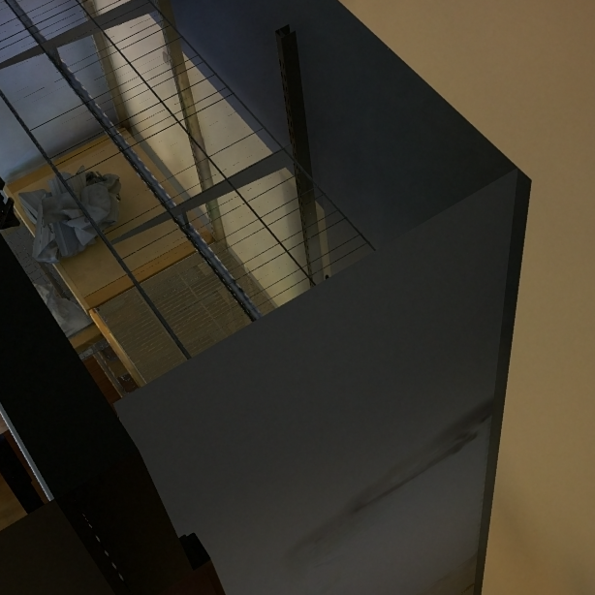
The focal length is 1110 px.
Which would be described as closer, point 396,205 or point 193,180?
point 396,205

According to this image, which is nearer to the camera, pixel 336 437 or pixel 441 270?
pixel 441 270

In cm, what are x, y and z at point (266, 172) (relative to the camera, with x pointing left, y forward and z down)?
(6.3, 228.5, -25.8)

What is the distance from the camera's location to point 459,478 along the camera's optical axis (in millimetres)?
2301

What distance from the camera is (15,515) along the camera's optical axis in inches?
158.98

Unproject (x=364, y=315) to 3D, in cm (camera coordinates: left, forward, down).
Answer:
(-9.8, 161.7, 2.6)

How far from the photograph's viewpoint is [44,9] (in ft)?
10.68

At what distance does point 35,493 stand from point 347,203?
220.7cm

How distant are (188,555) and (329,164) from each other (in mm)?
881

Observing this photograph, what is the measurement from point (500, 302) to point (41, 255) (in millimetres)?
1843

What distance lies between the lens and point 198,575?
1.72 meters

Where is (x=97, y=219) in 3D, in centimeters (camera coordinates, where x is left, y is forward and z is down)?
(59.5, 330.7, -23.2)

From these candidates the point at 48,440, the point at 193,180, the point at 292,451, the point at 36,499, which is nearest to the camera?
the point at 48,440

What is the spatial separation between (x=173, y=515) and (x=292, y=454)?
21.6 centimetres

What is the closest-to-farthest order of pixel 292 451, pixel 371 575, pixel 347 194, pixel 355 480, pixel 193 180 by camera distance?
pixel 292 451 < pixel 355 480 < pixel 347 194 < pixel 371 575 < pixel 193 180

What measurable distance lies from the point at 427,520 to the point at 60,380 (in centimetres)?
116.0

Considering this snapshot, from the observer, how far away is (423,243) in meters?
1.57

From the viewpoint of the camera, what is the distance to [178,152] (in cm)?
333.2

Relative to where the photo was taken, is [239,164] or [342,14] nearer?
[342,14]

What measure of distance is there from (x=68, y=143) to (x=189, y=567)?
7.433ft

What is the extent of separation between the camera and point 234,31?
233.8 centimetres

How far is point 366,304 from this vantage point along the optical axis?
1599mm

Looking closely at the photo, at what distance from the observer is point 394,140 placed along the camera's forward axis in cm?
189.8
